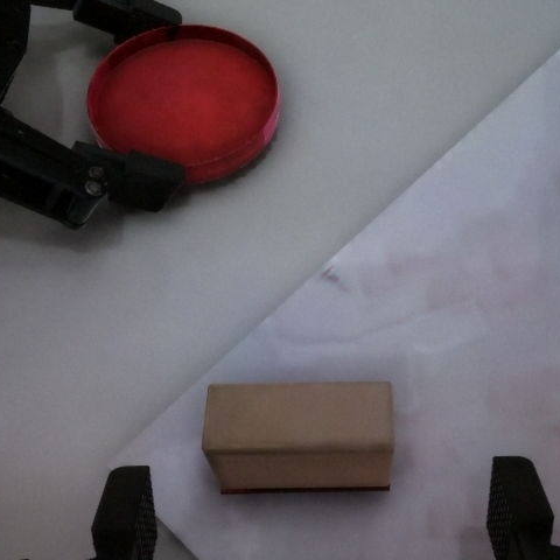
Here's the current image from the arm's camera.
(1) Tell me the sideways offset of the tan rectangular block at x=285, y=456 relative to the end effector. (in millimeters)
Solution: 8 mm left or so.
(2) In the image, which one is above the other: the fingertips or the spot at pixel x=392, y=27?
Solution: The spot at pixel x=392, y=27 appears above the fingertips in the image.
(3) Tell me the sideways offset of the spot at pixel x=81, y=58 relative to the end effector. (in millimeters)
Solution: 83 mm left or so.
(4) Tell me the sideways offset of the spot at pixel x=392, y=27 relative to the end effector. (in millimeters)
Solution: 31 mm right or so.
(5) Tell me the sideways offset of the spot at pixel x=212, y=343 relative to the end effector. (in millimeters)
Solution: 30 mm left or so.
